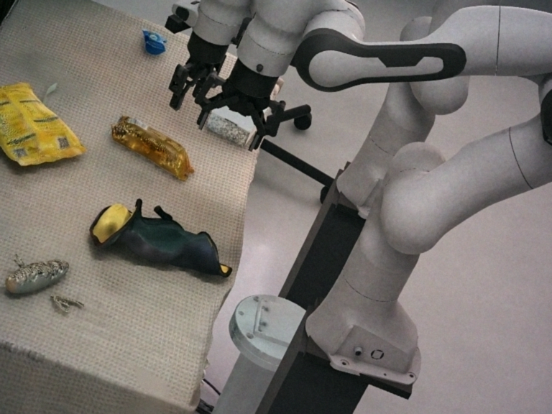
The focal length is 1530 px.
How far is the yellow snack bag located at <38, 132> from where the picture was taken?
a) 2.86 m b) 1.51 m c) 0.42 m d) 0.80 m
a
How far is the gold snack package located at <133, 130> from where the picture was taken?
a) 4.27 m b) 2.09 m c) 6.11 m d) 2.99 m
d
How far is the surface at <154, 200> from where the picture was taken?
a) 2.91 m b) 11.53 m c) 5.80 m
a
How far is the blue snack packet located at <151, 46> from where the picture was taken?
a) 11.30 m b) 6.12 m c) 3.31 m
c
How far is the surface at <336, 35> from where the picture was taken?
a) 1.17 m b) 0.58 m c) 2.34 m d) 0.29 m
c
